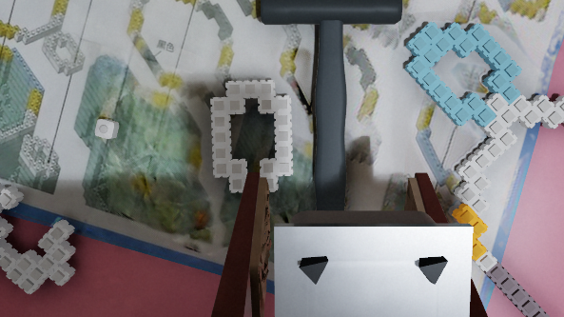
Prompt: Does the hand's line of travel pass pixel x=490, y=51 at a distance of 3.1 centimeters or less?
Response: no

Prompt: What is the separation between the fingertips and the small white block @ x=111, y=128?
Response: 9.2 centimeters

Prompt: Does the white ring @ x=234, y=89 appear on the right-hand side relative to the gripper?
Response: no

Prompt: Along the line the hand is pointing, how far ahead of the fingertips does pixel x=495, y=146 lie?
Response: 4.3 centimeters

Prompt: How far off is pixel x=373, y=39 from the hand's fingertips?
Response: 7.4 centimeters

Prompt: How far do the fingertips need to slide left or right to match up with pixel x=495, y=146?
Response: right by 5.8 centimeters

